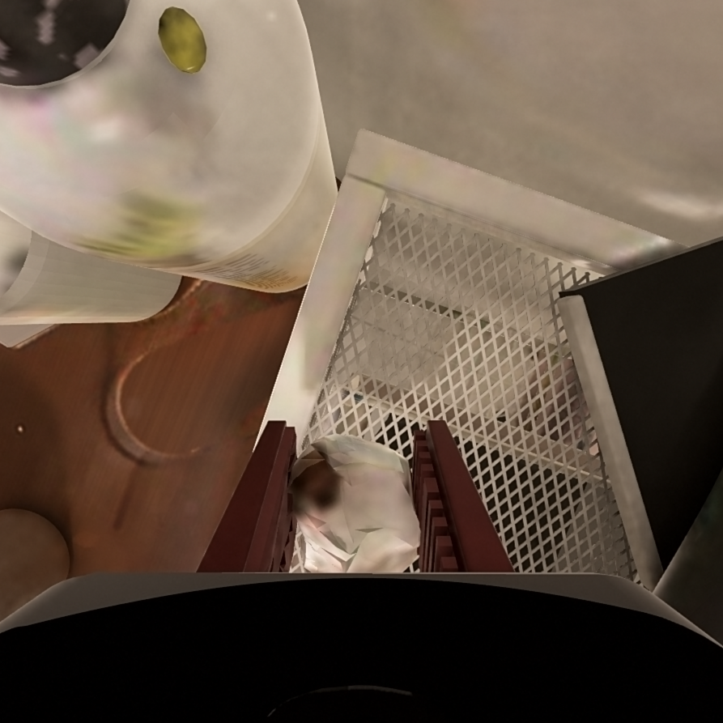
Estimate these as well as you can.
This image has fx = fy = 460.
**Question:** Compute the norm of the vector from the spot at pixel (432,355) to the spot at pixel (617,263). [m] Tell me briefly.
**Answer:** I'd say 0.058 m.

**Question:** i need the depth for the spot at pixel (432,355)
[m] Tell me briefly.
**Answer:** I'd say 0.137 m.

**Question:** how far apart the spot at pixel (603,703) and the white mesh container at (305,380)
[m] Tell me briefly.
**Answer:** Somewhere around 0.120 m.

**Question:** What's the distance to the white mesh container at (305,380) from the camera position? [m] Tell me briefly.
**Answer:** Roughly 0.135 m.

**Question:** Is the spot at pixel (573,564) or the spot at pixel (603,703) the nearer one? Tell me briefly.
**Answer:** The spot at pixel (603,703) is nearer the lens.

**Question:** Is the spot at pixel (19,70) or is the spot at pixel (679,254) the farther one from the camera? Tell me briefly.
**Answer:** Probably the spot at pixel (679,254).

